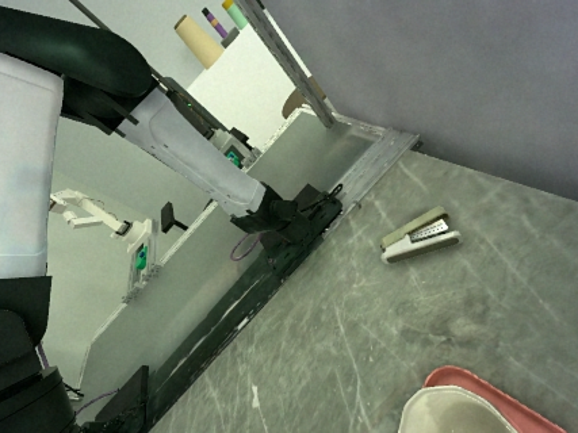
Prompt: How much farther than the spot at pixel (558,374) is the stapler seen at (428,234) from the camera?
Response: About 125 mm

Prompt: Let me know the depth of the spot at pixel (188,374).
Response: About 542 mm

Prompt: How far is the spot at pixel (558,374) located from the stapler seen at (428,234)?
Response: About 183 mm

Prompt: In this picture, how far from the camera is the spot at pixel (542,229)?
Response: About 270 mm

Prompt: Tell me how far into the scene the spot at pixel (547,129) sits, measured from the camera.
Response: About 258 mm

Prompt: How far off is the spot at pixel (53,399) from whoever took this picture?
Response: About 210 mm

Prompt: what is distance of the spot at pixel (96,306) to the camera
Response: About 1325 mm

